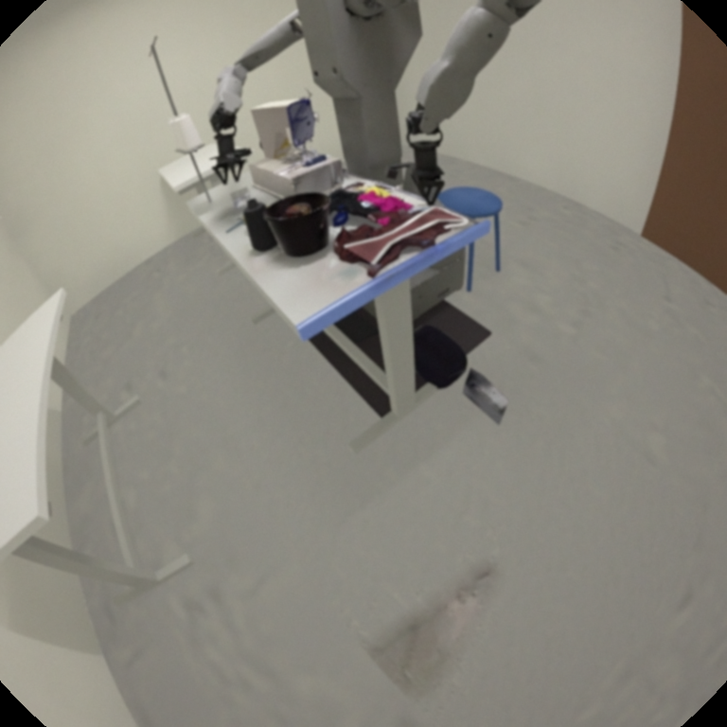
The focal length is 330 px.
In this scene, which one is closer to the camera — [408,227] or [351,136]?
[408,227]

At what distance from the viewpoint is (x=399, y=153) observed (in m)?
1.07

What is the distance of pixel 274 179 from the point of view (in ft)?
3.17

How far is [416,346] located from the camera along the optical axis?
135.0 centimetres

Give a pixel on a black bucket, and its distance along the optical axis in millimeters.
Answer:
(310, 233), 691 millimeters

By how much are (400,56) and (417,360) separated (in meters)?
1.17

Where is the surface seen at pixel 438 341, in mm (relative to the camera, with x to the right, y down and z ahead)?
(313, -93, 1357)

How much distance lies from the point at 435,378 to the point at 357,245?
73.1cm

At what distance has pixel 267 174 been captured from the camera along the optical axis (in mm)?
987

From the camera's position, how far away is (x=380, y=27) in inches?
26.78

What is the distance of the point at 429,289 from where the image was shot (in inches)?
56.41

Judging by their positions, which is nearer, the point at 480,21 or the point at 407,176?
the point at 480,21

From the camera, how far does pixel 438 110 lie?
0.56 metres

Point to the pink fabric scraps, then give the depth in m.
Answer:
(384, 204), 0.787 m

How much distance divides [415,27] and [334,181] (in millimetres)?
686

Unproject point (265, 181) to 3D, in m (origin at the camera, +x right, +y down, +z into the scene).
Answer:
(-0.351, -0.653, 1.034)

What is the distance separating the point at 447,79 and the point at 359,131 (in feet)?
1.81

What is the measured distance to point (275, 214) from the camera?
742mm

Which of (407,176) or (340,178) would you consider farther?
(407,176)
